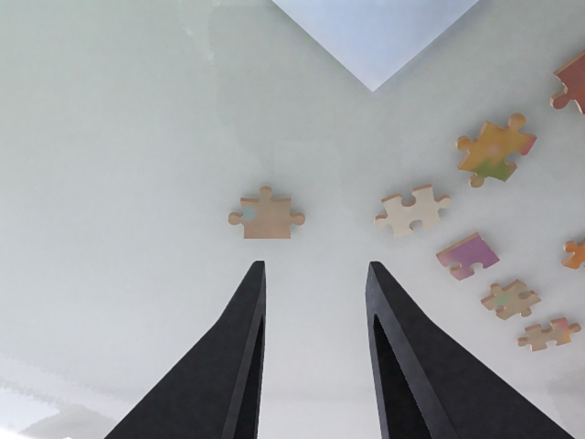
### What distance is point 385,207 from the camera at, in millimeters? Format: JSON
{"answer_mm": 156}

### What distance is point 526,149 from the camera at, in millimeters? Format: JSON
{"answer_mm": 141}

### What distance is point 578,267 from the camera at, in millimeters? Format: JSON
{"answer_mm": 175}

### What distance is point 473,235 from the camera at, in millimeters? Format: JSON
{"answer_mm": 166}

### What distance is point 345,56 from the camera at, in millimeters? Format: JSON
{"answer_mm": 123}

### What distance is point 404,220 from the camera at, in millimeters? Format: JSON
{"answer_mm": 160}

